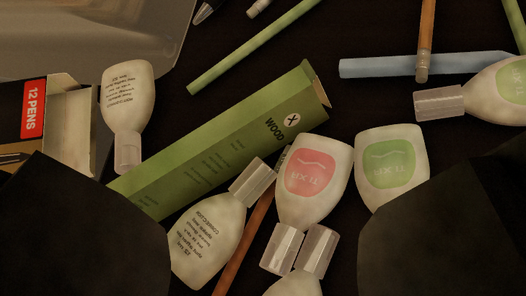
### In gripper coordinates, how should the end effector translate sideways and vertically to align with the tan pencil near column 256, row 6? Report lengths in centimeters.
left by 1.0cm, down by 3.2cm

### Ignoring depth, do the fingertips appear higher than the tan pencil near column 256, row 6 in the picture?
no

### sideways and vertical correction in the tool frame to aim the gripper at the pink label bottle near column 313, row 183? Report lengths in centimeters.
right by 2.2cm, down by 9.3cm

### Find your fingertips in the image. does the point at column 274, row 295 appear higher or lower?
lower

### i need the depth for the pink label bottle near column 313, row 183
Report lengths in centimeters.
28.6cm

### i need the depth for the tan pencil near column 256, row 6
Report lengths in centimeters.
36.2cm

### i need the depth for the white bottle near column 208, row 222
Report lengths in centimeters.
29.4cm

